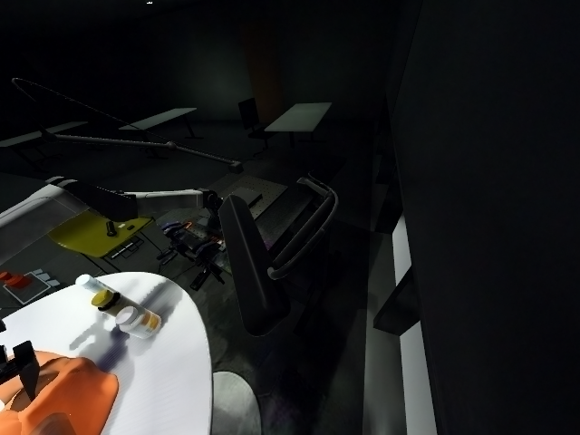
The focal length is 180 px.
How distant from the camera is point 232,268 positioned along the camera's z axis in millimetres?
174

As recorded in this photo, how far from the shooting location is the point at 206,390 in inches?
14.66

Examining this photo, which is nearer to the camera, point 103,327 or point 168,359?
point 168,359

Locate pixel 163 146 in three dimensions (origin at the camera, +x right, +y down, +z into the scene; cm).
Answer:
(-62.1, -35.0, 86.4)

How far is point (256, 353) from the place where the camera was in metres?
1.28

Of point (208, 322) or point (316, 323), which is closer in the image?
point (316, 323)

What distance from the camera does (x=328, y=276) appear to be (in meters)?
1.50

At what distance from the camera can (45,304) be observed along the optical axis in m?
0.58

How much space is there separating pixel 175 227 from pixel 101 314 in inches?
12.89

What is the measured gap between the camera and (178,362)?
0.41 meters

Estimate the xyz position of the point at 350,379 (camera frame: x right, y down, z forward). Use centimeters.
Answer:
(38.8, 104.2, 113.2)

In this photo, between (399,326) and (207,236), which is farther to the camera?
(399,326)

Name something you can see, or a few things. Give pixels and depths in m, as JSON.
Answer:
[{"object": "white pill bottle", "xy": [139, 329], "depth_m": 0.430}]

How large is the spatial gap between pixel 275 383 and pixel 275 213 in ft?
3.83

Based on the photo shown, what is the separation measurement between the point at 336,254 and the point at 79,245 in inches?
77.25

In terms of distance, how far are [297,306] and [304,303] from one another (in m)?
0.17

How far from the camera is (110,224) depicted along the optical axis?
1.34m

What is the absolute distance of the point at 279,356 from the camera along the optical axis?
49.31 inches
